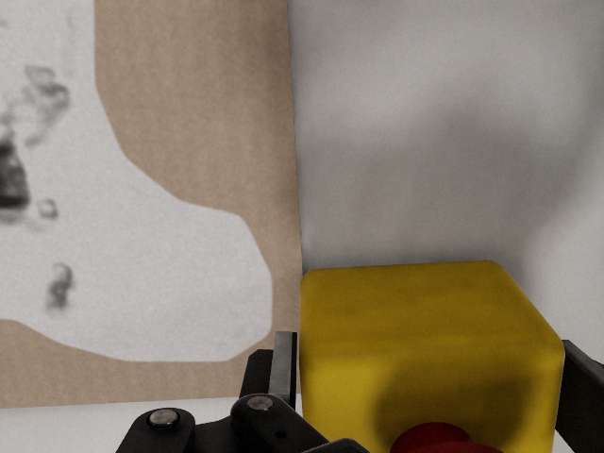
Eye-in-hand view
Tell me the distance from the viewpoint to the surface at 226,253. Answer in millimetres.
186 mm
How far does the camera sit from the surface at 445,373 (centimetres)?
14.1 cm
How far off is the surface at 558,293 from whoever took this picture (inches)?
7.7 in
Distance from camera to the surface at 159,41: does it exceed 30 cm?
No
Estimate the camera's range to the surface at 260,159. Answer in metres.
0.174 m
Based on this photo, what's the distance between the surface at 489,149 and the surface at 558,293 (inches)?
2.4 in
